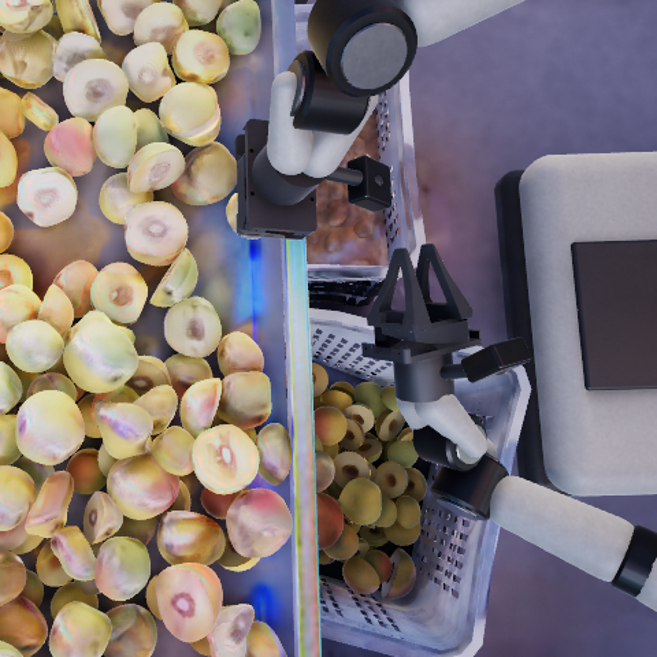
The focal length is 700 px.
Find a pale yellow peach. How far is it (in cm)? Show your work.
Pixel: (174, 114)
Edges: (160, 105), (216, 110)
Span in pixels = sqrt((216 - 160)**2 + (110 - 105)**2) = 56 px
Actual span ~ 5.8 cm
Depth = focal length * actual span / span in pixels = 700 * 5.8 / 56 = 72.5 cm
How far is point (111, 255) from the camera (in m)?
0.747
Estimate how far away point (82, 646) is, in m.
0.613
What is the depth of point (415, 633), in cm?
85.2
